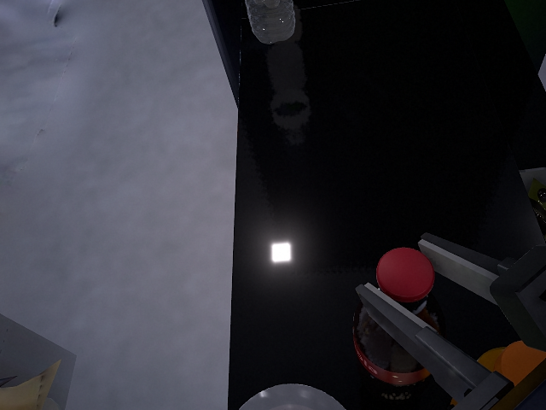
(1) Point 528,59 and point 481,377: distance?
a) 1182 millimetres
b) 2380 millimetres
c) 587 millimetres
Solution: a)
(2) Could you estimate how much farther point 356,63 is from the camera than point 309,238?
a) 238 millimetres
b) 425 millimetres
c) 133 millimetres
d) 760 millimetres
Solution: c)
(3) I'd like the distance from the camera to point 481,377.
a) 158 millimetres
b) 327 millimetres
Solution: a)
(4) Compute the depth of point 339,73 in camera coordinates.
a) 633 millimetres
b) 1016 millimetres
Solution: a)
